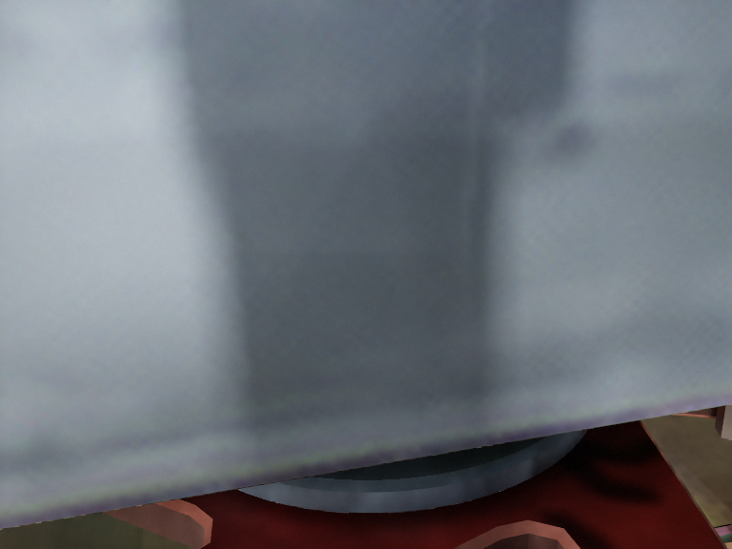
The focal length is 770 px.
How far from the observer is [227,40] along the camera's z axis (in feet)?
0.255

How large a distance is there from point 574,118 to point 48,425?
0.231 feet

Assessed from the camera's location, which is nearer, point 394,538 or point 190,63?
point 190,63

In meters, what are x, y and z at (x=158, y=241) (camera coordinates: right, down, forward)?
(-0.023, -0.004, 0.083)

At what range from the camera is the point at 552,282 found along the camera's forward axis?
96 mm

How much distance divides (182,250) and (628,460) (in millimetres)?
84

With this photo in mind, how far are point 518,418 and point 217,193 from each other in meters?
0.050

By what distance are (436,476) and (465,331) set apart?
30 mm

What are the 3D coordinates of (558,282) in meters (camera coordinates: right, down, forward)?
(0.024, 0.001, 0.096)

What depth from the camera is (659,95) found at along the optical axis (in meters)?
0.090

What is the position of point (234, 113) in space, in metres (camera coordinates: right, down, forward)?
(-0.014, -0.017, 0.080)

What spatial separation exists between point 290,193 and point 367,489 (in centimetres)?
5.1

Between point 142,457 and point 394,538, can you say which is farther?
point 394,538

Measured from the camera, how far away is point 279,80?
0.080 metres

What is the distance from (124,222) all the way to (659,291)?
0.220 feet

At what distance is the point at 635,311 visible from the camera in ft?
0.329

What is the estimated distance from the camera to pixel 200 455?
9.4 cm

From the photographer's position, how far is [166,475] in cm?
9.4

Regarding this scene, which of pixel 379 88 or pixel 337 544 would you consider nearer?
pixel 379 88

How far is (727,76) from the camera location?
9.1 centimetres

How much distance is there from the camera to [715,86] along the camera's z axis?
0.091m
